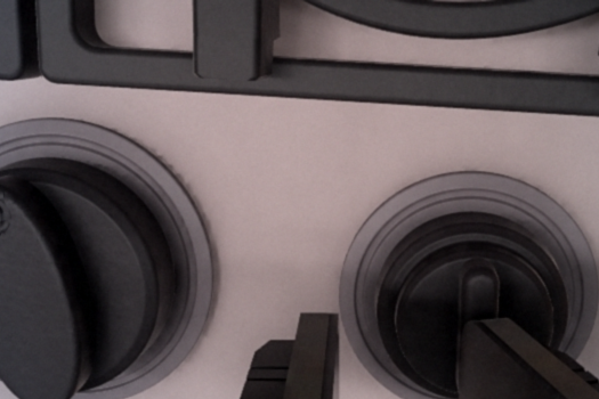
Relative to the jaws, the side-to-side position of the knob at 95,220 is 2.3 inches to the left.
On the wrist cam picture, the knob at 95,220 is away from where the fingers aim, vertically, by 0.9 inches up.
The distance separating pixel 470,11 from the fingertips is 2.5 inches.
Lining my fingers up with pixel 453,113 takes a sideways move of 0.4 inches to the right.
In the wrist camera image, the vertical offset of pixel 453,113 from the gripper's pointing line is 1.7 inches up.
